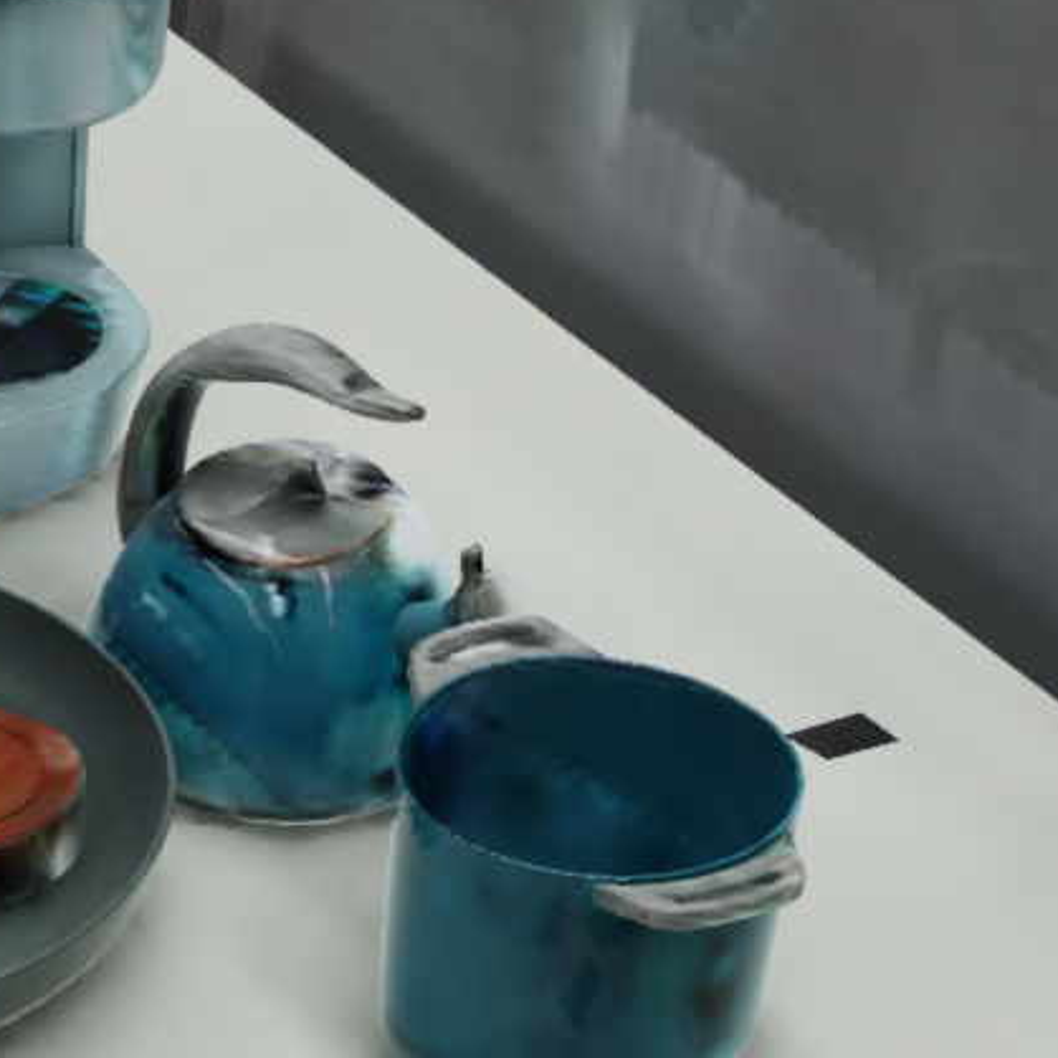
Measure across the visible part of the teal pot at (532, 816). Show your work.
True size ≈ 11.0 cm
Edge pixels: (389, 836), (794, 836)
Size in pixels = 794 - 389 = 405 px
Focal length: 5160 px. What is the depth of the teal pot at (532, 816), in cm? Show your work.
Depth = focal length * true size / size in pixels = 5160 * 11.0 / 405 = 140.1 cm
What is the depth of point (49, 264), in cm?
173.0
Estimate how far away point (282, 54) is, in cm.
246.3
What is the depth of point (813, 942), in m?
1.494
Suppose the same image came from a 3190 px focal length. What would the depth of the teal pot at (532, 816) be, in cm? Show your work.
Depth = focal length * true size / size in pixels = 3190 * 11.0 / 405 = 86.6 cm
